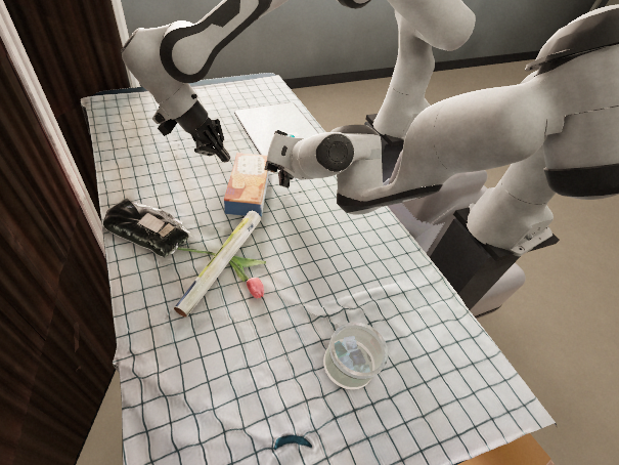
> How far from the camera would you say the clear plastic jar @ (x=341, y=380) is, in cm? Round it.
63
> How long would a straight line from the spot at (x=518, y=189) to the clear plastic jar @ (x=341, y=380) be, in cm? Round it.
58
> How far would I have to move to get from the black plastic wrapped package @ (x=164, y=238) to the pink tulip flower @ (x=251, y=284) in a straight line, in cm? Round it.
24
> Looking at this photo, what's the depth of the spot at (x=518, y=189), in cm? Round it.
85
